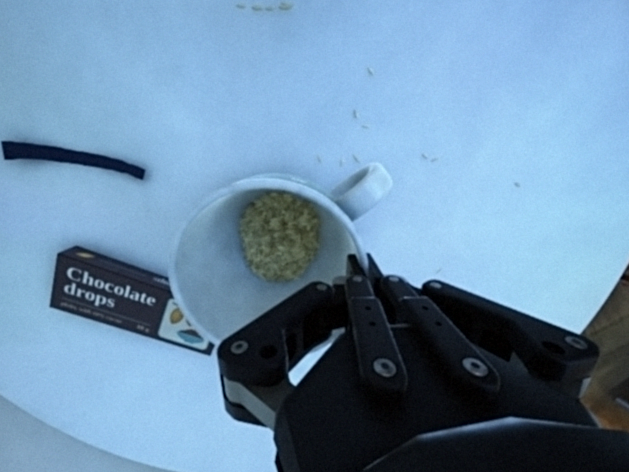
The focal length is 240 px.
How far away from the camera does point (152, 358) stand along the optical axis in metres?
0.28

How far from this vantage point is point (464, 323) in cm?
11.4

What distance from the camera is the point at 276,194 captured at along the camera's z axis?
0.20 m

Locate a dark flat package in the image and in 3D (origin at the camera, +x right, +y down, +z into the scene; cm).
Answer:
[106,301], at (-19.6, 6.2, 23.1)

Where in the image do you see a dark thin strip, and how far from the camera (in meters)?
(63,154), 0.204 meters

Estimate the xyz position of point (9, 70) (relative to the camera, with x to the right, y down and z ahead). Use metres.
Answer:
(-0.230, -0.125, 0.185)

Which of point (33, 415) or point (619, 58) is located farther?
point (33, 415)

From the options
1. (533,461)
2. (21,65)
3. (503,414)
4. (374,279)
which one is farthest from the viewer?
(21,65)

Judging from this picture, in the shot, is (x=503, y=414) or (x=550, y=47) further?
(x=550, y=47)

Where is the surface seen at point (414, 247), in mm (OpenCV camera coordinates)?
(102, 12, 248)

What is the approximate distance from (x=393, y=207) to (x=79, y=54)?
279 mm

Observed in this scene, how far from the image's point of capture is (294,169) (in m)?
0.22

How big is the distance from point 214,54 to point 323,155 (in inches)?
4.40

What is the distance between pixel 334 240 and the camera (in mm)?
214

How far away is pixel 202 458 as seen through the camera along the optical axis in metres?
0.34

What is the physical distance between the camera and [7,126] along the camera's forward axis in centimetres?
19.7

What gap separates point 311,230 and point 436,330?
142mm

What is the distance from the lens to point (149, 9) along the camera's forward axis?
17.7 cm

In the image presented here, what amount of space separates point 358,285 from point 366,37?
19.1 cm
